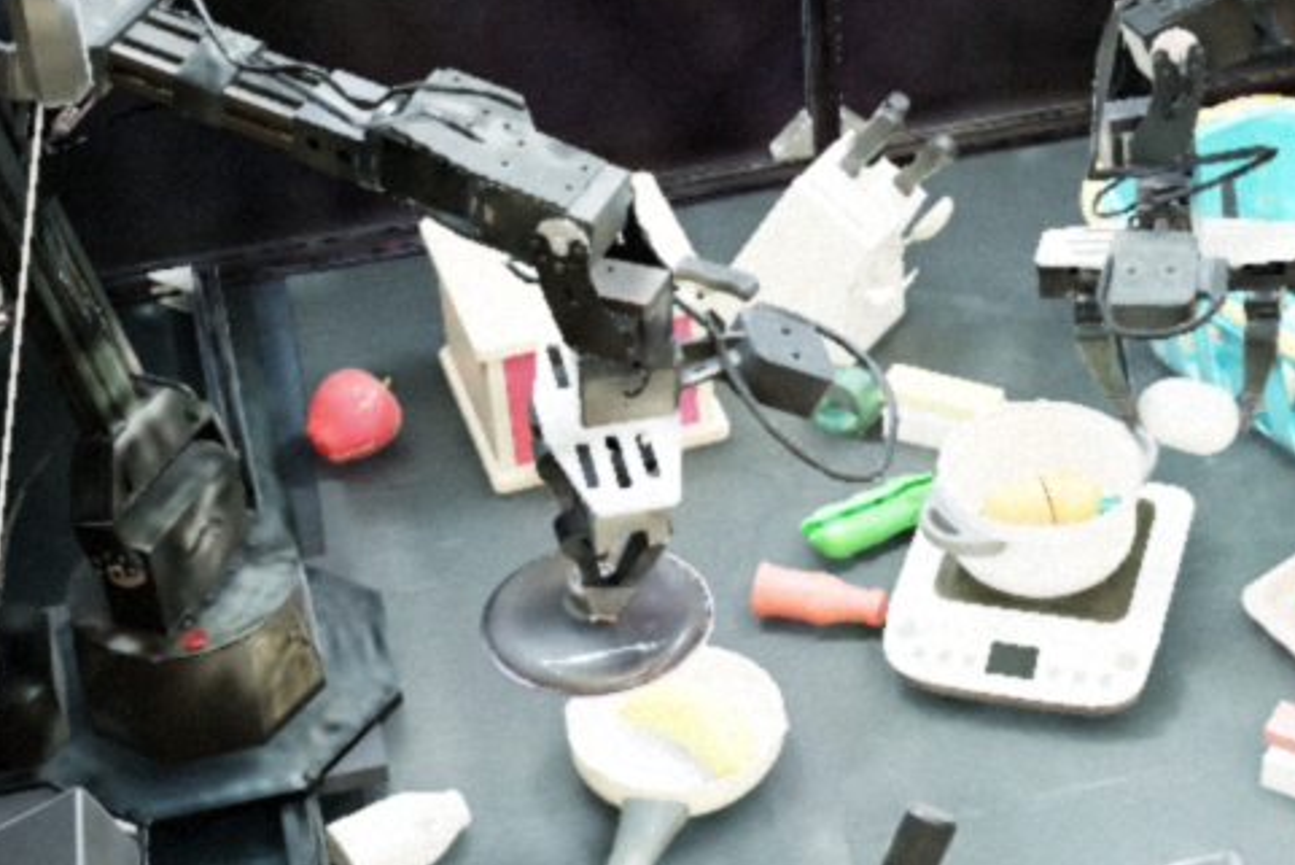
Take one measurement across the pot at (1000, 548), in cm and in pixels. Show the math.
Actual size ≈ 11.7 cm
Edge pixels: (939, 464), (1135, 529)
Size in pixels = √((1135 − 939)² + (529 − 464)²) = 206 px
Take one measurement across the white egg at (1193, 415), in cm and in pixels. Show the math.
Actual size ≈ 5.9 cm
Edge pixels: (1136, 401), (1238, 427)
Size in pixels = √((1238 − 1136)² + (427 − 401)²) = 105 px
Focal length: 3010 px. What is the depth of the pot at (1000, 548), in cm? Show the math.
Depth = focal length × actual size ÷ size in pixels = 3010 × 11.7 ÷ 206 = 171.0 cm
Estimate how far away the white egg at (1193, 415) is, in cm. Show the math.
Depth = focal length × actual size ÷ size in pixels = 3010 × 5.9 ÷ 105 = 169.1 cm
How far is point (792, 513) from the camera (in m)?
1.82
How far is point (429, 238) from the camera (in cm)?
186.8
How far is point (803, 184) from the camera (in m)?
1.87
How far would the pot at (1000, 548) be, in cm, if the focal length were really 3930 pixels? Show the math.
Depth = focal length × actual size ÷ size in pixels = 3930 × 11.7 ÷ 206 = 223.2 cm
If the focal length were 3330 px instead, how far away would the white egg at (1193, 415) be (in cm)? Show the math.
Depth = focal length × actual size ÷ size in pixels = 3330 × 5.9 ÷ 105 = 187.1 cm
